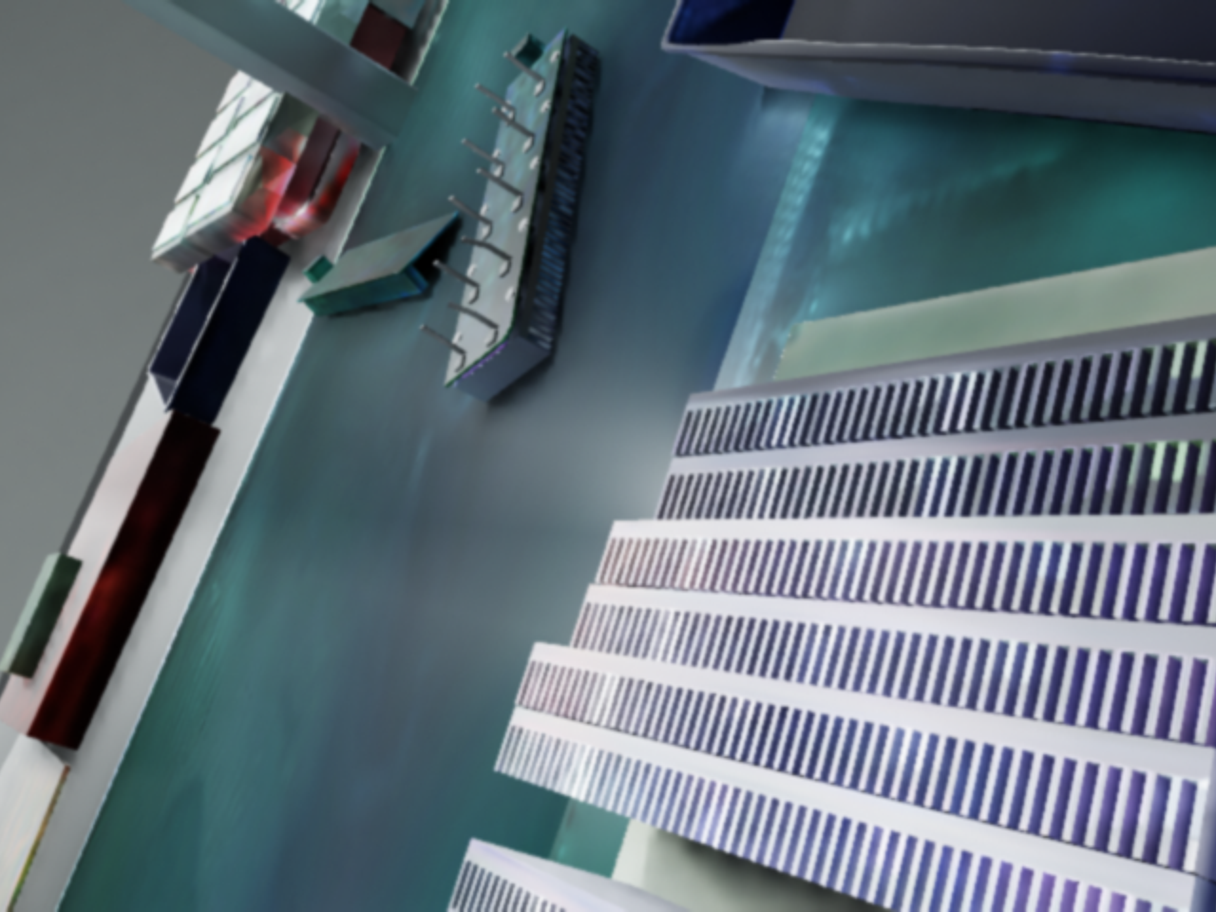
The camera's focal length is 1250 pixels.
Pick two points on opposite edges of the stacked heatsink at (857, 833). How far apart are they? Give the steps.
True span ≈ 1.4 cm
Edge pixels: (843, 892), (867, 794)
Span in the image = √((867 - 843)² + (892 - 794)²) = 101 px
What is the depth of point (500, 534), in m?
0.427
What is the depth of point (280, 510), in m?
0.644
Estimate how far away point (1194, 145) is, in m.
0.247
